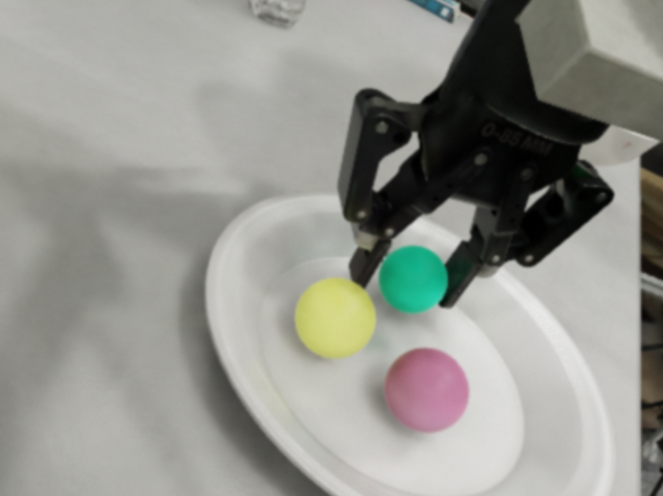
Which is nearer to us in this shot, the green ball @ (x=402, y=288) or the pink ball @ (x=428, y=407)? pink ball
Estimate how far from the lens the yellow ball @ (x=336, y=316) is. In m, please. 0.267
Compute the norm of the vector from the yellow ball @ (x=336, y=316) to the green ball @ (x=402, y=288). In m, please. 0.067
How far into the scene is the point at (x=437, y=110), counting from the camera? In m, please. 0.259
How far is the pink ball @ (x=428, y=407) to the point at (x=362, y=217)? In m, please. 0.095
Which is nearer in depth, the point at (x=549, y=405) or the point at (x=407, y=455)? point at (x=407, y=455)
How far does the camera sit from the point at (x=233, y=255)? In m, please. 0.284
